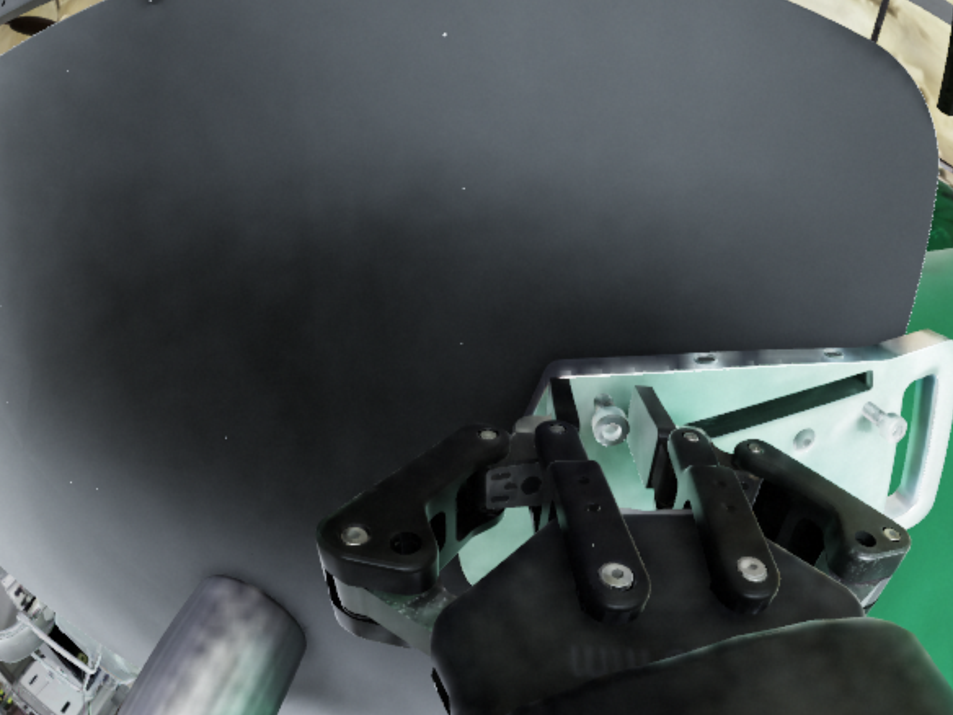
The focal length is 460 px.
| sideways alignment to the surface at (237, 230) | left: 15.9 cm |
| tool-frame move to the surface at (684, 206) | right: 3.7 cm, up: 7.3 cm, forward: 2.9 cm |
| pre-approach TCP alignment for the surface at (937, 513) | right: 34.0 cm, down: 15.2 cm |
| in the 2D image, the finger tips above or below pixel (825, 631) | above |
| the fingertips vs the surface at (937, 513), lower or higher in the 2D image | higher |
